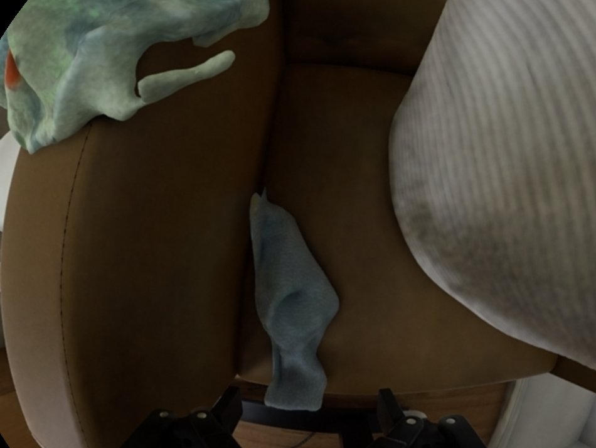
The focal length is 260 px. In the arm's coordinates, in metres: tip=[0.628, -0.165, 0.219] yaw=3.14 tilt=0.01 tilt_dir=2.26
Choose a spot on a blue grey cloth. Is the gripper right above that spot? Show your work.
Blue grey cloth: pixel (299, 286)
Going straight down, the gripper lands at: (314, 338)
Error right in the picture ≈ -0.012 m
Error up in the picture ≈ 0.068 m
Picture right, in the arm's axes = (cos(yaw), sin(yaw)) = (cos(3.14), sin(3.14)) = (-1.000, 0.002)
Picture up, in the arm's axes = (-sin(yaw), cos(yaw)) = (-0.002, -1.000)
Move = error right * picture right + error up * picture up = -0.012 * (-1.000, 0.002) + 0.068 * (-0.002, -1.000) = (0.012, -0.068) m
Target = tip + move = (0.628, -0.165) + (0.012, -0.068) = (0.640, -0.233) m
Distance to move = sqrt(0.012^2 + (-0.068)^2) = 0.069 m
Lined up (within 0.02 m)? 0.069 >= 0.02, so no
